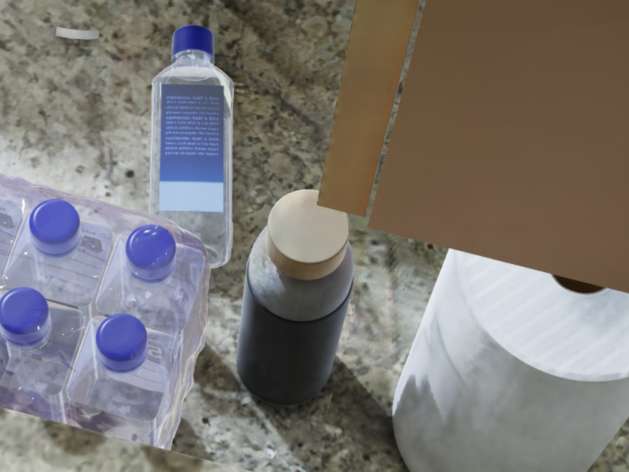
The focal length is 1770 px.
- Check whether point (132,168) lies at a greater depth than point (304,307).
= Yes
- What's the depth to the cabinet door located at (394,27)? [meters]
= 0.53
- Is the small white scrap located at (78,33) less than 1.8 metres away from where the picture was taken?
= Yes
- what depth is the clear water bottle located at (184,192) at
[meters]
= 1.23
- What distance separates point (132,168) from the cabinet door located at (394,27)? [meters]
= 0.79
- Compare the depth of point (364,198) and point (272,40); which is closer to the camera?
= point (364,198)
